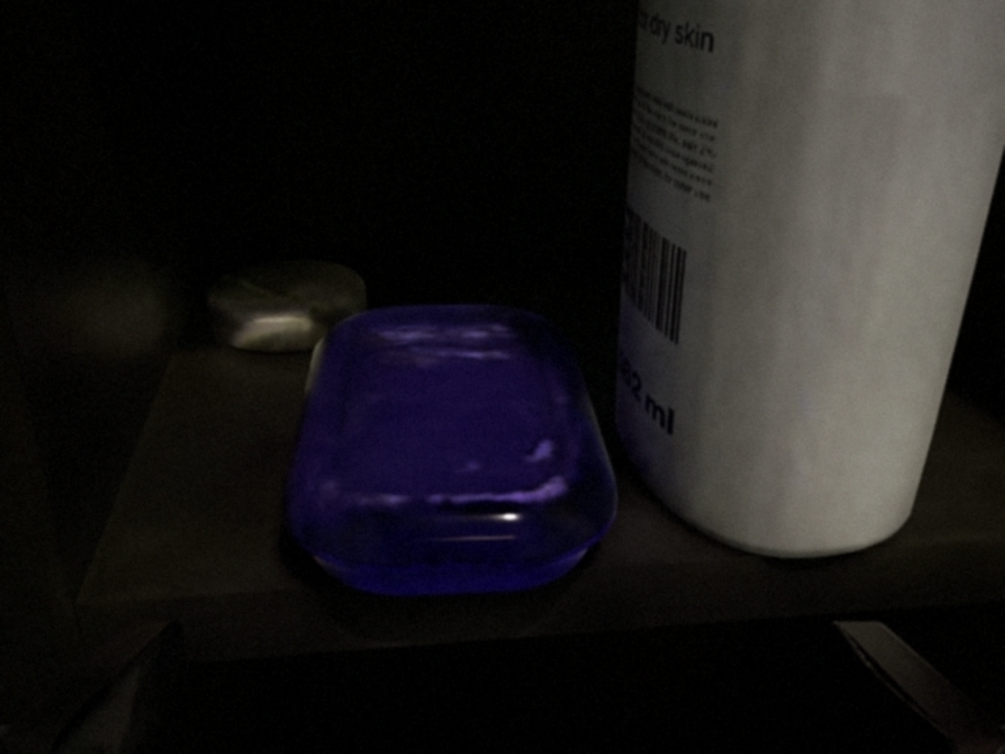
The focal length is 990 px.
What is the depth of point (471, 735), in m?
0.490
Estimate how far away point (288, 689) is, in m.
0.462
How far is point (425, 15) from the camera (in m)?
0.338
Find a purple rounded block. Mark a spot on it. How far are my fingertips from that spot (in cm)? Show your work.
Where the fingertips would meet: pixel (503, 659), depth ≈ 14.2 cm
Purple rounded block: pixel (444, 461), depth ≈ 20.3 cm
Ahead = object depth − fingertip depth = 20.3 − 14.2 = 6.1 cm
Right of the fingertips ≈ -1.2 cm
Down from the fingertips ≈ -2.3 cm
Straight-line distance = √(ahead² + right² + down²) = √(6.1² + (-1.2)² + (-2.3)²) = 6.6 cm
